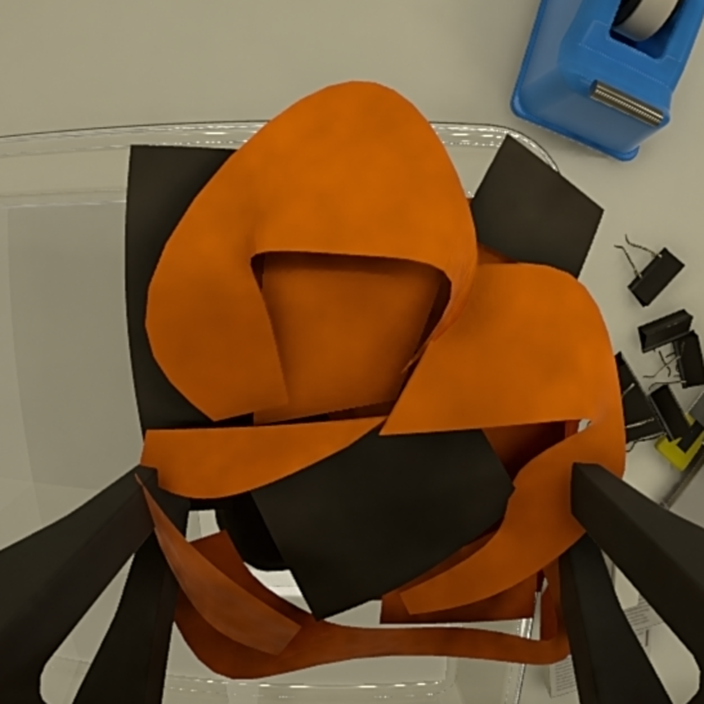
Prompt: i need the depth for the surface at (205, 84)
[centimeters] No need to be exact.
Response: 19 cm, roughly.

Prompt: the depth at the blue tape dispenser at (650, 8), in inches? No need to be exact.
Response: I'd estimate 6 in.

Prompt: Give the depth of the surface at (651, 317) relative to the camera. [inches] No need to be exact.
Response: It's about 8 in away.

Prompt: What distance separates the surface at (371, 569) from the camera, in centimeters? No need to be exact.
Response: Roughly 11 cm from the viewpoint.

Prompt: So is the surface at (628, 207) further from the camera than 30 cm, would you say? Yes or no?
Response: No.

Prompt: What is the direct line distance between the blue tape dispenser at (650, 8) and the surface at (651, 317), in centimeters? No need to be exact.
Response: I'd say 12 cm.

